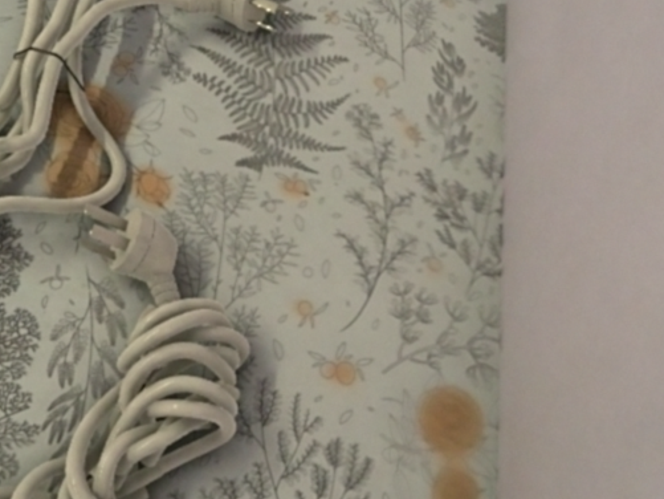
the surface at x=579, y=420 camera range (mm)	287
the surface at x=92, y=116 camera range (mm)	366
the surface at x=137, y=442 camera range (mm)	273
